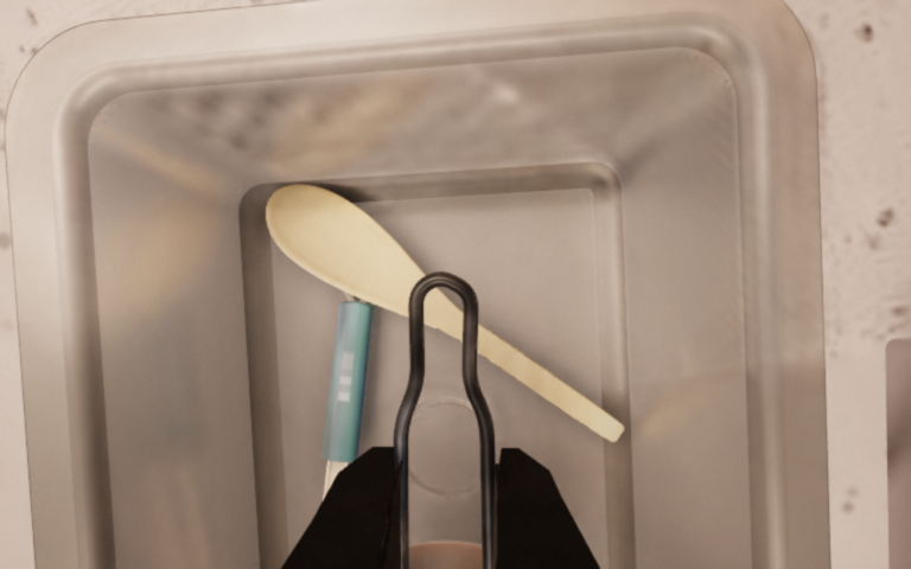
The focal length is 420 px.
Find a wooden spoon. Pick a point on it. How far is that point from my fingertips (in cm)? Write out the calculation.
Where the fingertips would meet: at (446, 473), depth ≈ 9.3 cm
Wooden spoon: at (348, 253), depth ≈ 15.9 cm
Forward = object depth − fingertip depth = 15.9 − 9.3 = 6.6 cm
Right of the fingertips ≈ -3.9 cm
Down from the fingertips ≈ -5.4 cm
Straight-line distance = √(forward² + right² + down²) = √(6.6² + (-3.9)² + (-5.4)²) = 9.4 cm
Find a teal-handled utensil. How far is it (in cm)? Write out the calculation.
Position in the image: (349, 385)
Edge pixels: (328, 394), (365, 399)
Apparent size = √((365 − 328)² + (399 − 394)²) = 37 px
Actual size ≈ 1.4 cm
Depth = focal length × actual size ÷ apparent size = 420 × 1.4 ÷ 37 = 15.9 cm
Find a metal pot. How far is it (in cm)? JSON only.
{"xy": [453, 558], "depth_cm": 10.2}
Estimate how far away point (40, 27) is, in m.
0.101
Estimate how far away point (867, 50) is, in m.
0.090
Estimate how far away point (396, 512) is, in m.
0.082
